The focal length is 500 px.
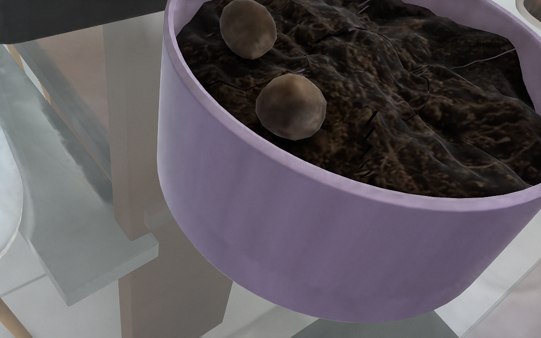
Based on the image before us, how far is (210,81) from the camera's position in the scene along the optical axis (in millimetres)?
172

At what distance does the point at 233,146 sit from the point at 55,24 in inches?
6.63

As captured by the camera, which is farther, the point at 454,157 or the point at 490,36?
the point at 490,36

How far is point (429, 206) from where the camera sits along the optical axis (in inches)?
5.22

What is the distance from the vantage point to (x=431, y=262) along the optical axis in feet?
0.505

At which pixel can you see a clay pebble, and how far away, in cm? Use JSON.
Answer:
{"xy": [294, 102], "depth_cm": 15.0}

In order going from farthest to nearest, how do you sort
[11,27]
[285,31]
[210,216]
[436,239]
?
[11,27], [285,31], [210,216], [436,239]

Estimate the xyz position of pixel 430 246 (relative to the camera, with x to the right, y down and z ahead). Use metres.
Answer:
(0.047, 0.023, 0.147)

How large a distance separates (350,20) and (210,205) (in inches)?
4.49

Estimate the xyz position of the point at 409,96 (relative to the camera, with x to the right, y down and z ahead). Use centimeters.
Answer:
(5.4, -2.8, 19.5)

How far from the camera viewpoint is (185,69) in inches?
5.91

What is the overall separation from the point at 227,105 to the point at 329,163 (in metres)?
0.039

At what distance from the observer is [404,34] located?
0.221m

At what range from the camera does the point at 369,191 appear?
0.131 meters

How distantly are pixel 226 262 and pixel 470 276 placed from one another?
87 millimetres

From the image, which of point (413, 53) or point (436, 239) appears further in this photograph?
point (413, 53)

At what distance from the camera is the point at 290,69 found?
0.188 metres

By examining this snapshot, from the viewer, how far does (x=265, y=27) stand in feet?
0.581
